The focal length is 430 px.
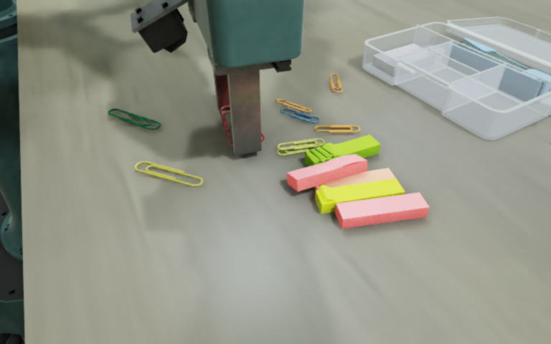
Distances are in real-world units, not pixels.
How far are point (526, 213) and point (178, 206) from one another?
0.201 metres

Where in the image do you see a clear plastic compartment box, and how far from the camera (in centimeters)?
[504,99], 34.3 centimeters

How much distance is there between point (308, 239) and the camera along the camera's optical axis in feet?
0.762

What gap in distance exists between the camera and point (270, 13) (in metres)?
0.185

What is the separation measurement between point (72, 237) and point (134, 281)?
5.0 centimetres

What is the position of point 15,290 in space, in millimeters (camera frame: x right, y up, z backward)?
(-466, -213, -774)

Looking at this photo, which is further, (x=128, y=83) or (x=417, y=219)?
(x=128, y=83)

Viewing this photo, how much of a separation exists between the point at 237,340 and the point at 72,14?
462mm

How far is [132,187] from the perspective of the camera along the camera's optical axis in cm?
26.6

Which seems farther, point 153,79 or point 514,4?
point 514,4

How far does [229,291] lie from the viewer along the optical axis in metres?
0.207

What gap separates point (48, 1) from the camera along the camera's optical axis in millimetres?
539

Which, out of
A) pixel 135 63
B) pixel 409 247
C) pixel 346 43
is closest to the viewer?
pixel 409 247

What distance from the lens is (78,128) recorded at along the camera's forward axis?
317mm

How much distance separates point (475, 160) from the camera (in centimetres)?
28.6

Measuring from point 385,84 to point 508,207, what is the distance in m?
0.156

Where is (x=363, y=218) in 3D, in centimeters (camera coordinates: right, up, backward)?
(4.8, -2.6, -23.6)

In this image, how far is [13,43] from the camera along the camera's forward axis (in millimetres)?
622
